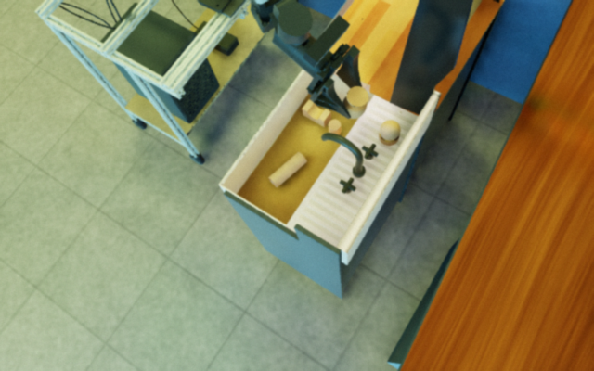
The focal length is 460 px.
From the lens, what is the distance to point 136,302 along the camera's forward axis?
56.06 inches

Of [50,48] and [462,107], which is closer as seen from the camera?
[462,107]

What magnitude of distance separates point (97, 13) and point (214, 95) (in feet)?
2.542

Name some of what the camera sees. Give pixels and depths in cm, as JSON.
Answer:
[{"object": "pale wooden ball", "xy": [390, 132], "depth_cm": 89.8}, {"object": "pale wooden cylinder", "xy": [290, 167], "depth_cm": 101.1}, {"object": "pale wooden block", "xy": [325, 116], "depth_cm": 104.3}]

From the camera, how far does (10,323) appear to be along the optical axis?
1442mm

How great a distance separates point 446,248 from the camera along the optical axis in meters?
1.387

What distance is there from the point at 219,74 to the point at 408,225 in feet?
2.497

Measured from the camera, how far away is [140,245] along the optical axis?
4.879 ft

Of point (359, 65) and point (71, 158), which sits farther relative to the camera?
point (71, 158)

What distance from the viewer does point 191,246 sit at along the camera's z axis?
1469 mm

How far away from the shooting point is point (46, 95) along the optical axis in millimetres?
1729

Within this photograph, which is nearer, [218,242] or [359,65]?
[359,65]

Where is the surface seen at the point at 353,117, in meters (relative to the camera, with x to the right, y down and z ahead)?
(0.110, -0.134, 0.911)

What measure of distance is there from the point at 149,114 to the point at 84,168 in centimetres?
35.4

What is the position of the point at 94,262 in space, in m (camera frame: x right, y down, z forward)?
(-0.649, 0.245, 1.483)

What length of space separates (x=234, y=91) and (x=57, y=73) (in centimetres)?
70.1

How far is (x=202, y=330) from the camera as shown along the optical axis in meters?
1.375

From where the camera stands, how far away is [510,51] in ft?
4.453
